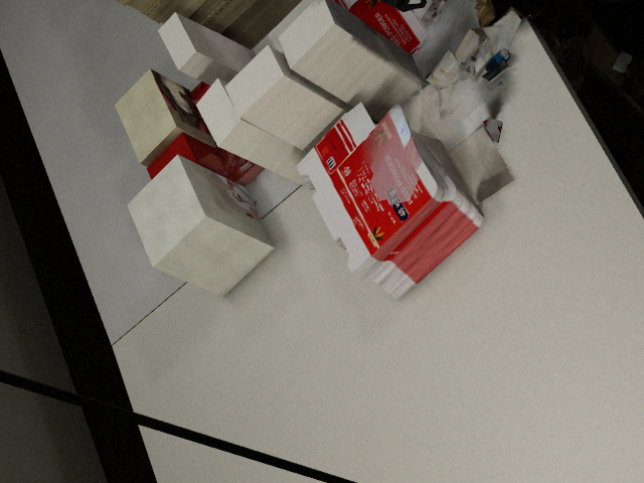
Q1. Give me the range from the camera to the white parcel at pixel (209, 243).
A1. Depth: 3.51 m.

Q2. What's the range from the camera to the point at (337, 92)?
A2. It's roughly 3.39 m from the lens.

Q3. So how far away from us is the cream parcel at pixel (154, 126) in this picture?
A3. Close to 3.71 m.

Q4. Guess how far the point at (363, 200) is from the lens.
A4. The depth is 3.29 m.

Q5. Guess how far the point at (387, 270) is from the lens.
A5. Roughly 3.27 m.

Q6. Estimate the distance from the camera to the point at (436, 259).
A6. Roughly 3.27 m.

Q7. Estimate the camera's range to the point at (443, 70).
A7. 3.38 m or so.

